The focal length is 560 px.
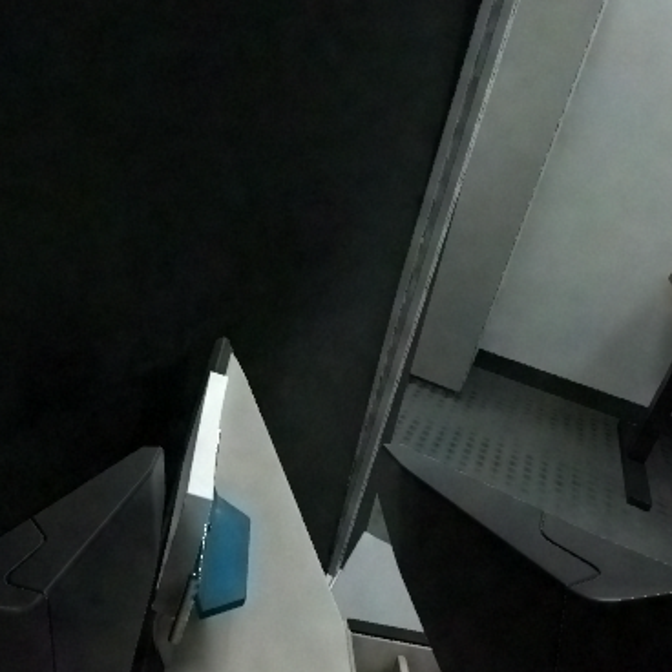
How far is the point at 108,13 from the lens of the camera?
155 mm

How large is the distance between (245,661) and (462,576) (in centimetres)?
9.7

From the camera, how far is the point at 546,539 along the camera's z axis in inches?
2.83

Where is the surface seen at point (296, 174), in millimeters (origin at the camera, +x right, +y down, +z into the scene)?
(-25, -90, 301)

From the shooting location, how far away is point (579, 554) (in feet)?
0.224

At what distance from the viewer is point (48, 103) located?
0.482 feet

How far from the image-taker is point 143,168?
0.192 metres

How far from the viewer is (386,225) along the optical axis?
470 millimetres

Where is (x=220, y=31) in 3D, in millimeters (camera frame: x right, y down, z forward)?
(-47, -120, 205)

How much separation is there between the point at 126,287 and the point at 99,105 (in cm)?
7.0

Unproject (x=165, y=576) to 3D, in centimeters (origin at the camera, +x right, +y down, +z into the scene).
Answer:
(-3.4, 4.6, 10.5)

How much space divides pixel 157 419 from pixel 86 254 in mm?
104

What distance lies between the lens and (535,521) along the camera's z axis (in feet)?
0.251

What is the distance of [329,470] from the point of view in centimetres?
57.5

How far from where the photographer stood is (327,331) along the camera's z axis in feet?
1.416
